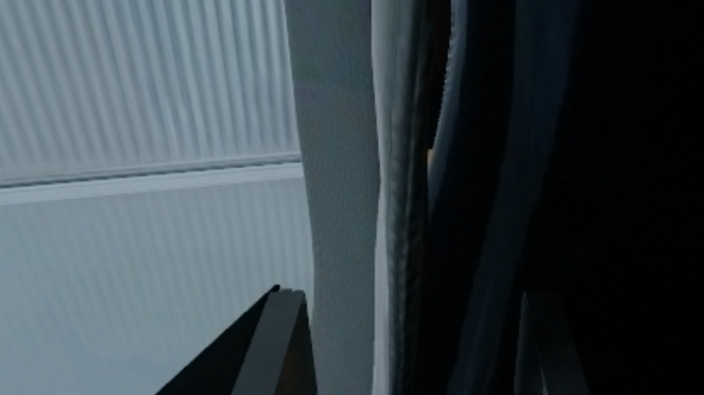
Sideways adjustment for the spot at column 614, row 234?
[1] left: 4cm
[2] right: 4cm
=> [2] right: 4cm
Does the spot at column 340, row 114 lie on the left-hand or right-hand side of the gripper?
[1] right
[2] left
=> [2] left
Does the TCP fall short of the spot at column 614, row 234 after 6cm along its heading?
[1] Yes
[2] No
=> [2] No
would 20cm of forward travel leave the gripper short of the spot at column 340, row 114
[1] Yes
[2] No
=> [2] No
